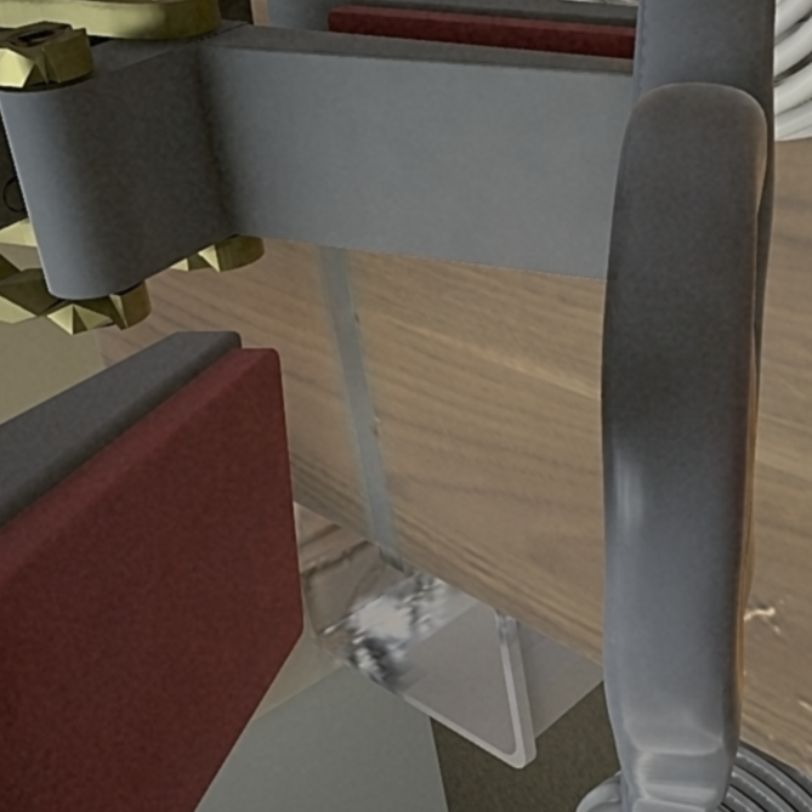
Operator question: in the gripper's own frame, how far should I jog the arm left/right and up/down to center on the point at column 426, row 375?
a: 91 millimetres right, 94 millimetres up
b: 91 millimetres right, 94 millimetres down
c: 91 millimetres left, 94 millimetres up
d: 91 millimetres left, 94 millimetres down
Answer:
d
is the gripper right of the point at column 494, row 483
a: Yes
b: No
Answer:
a
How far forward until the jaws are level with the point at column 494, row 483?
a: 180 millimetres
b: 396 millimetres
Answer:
b
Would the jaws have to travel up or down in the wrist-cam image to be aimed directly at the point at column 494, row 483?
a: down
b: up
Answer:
a
